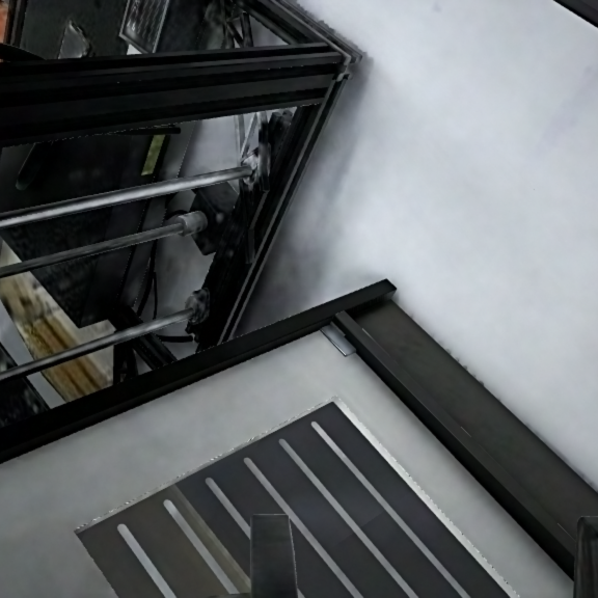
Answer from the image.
Should the end effector go left or right so it's aligned with pixel (540, 152)? Answer: right
what is distance of pixel (297, 375) to the camera Answer: 55.5 cm
Pixel (540, 152) is how far from the camera? Answer: 54.8 cm
Quick one: in the hand's frame, is pixel (540, 152) up or down from the tool line, and how far? Answer: 8.6 cm up
Does the extended centerline of the gripper come within 3 cm of pixel (297, 375)? Answer: nope
